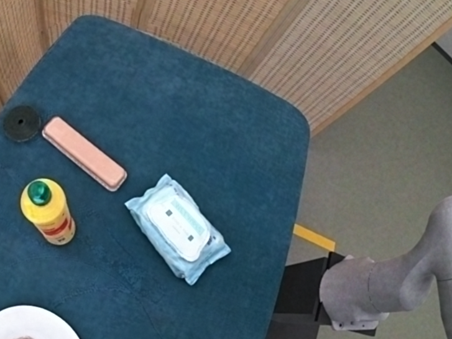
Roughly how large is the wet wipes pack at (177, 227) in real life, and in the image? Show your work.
Actual size ≈ 18.1 cm
Opposite edges: (148, 189), (207, 266)
Apparent size = √((207 - 148)² + (266 - 189)²) = 97 px
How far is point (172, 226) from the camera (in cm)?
54.8
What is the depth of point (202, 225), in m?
0.561
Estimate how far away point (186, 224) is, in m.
0.555
